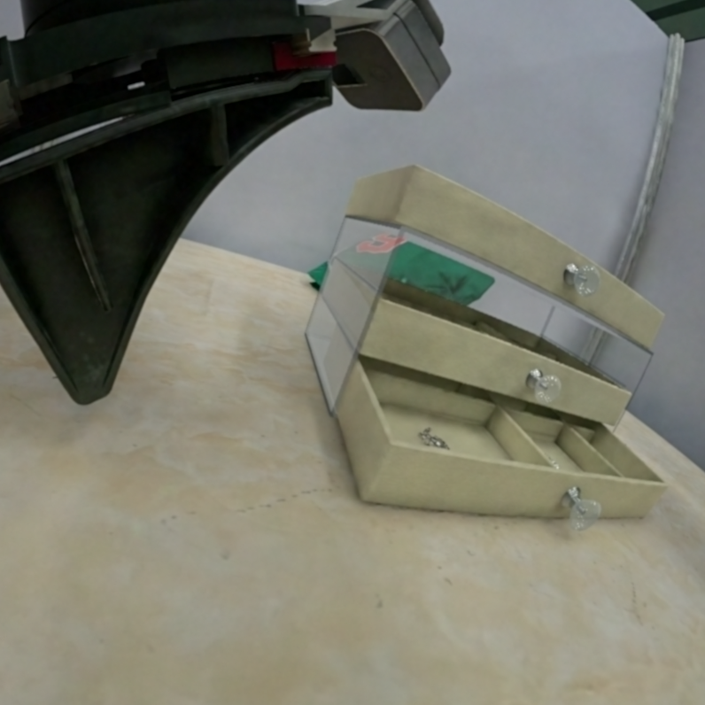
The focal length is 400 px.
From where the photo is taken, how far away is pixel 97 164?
0.257 ft

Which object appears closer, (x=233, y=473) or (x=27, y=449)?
(x=27, y=449)

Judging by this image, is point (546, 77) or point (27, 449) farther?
point (546, 77)

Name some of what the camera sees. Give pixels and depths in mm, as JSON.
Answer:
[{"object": "clear acrylic jewelry box", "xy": [391, 257], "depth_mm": 183}, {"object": "beige jewelry tray", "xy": [523, 245], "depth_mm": 195}]

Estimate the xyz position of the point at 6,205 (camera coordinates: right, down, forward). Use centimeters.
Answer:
(-8.2, -3.7, 6.5)

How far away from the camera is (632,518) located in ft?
0.690

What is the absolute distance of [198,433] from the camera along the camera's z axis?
0.497 feet

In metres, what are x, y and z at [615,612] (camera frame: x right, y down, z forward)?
(0.116, 0.111, 0.120)

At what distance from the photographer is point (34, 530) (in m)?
0.075

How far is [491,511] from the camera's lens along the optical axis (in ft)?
0.544

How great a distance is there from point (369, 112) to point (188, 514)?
0.675 m

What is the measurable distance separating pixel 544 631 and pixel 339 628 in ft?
0.254

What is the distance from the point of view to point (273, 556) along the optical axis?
0.353ft

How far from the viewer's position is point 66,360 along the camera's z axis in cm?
9.6

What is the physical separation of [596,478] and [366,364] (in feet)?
0.534

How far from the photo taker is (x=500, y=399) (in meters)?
0.303

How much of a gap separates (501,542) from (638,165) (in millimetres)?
966

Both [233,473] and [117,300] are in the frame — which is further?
[233,473]
